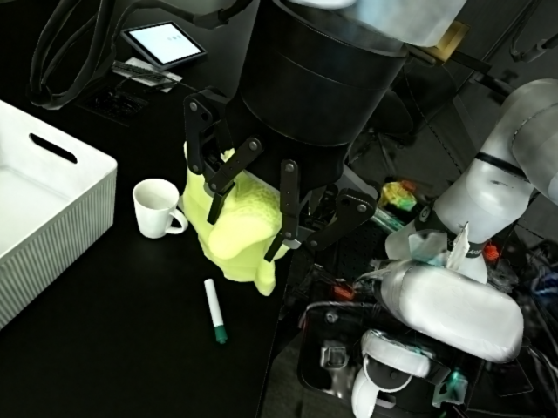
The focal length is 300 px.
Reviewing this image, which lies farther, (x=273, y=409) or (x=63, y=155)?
(x=273, y=409)

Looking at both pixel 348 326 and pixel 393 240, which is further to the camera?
pixel 393 240

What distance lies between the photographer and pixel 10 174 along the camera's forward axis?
0.591 meters

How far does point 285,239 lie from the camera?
0.753 feet

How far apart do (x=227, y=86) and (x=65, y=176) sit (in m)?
0.724

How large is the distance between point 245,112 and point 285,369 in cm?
128.5

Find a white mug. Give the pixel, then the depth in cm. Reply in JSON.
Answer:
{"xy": [147, 198], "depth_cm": 59.7}

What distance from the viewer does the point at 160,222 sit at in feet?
1.851

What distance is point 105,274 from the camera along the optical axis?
0.532 metres

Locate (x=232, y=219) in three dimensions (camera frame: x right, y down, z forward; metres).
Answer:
(-0.037, 0.008, 0.232)

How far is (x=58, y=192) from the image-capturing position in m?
0.596

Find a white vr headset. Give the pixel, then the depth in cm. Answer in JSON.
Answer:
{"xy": [489, 337], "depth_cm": 38.2}

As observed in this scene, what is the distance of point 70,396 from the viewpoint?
0.409m

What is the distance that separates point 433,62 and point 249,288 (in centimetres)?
51.5

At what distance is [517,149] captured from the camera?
465 mm

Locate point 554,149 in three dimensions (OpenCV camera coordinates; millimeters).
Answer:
(344, -75, 397)

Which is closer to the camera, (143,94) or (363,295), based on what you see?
(363,295)

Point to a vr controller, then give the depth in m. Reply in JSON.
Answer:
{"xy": [393, 374], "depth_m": 0.423}

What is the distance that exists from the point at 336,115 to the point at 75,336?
1.741 ft

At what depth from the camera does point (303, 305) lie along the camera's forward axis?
0.662 meters

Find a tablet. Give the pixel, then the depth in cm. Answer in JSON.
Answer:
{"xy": [172, 44], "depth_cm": 108.5}
